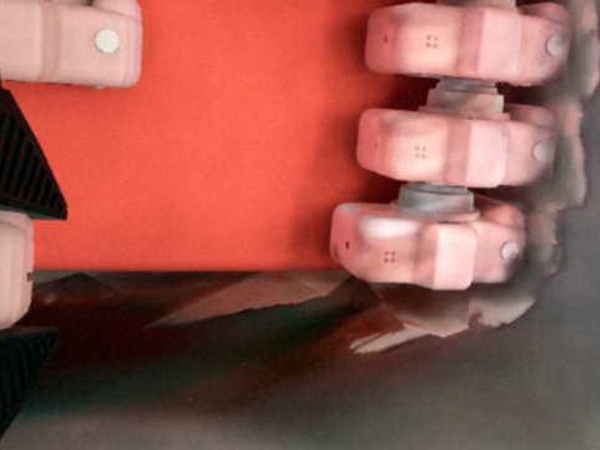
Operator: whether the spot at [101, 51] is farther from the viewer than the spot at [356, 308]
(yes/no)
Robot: no
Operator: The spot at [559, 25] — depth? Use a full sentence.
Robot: Looking through the camera, the spot at [559, 25] is about 32.5 cm away.
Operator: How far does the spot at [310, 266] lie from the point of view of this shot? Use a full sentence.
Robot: Measured from the camera, the spot at [310, 266] is 37.4 cm away.
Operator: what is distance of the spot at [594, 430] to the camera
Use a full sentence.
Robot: The distance between the lens and the spot at [594, 430] is 27.4 cm.
